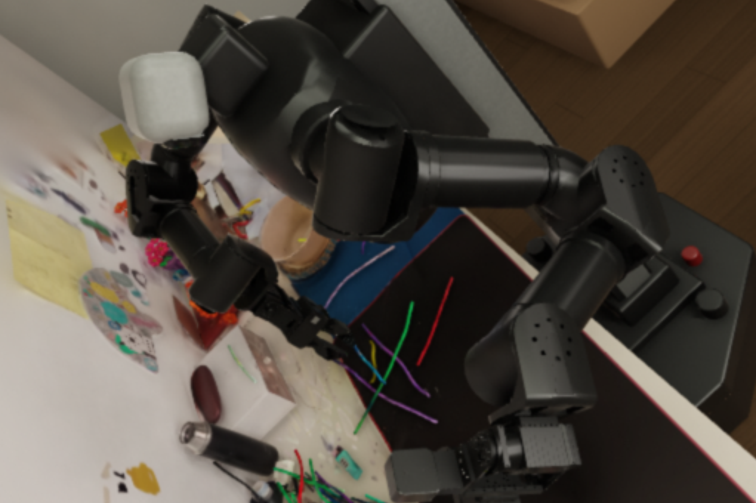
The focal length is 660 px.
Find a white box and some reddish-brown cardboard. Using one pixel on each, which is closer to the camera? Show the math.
White box: at (250, 401), depth ≈ 138.8 cm
Reddish-brown cardboard: at (210, 329), depth ≈ 171.7 cm
Compare the depths: 138.8 < 171.7
Closer to the camera: white box
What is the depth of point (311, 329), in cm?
122.6
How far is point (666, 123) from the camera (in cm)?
200.9
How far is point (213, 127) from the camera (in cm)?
117.1
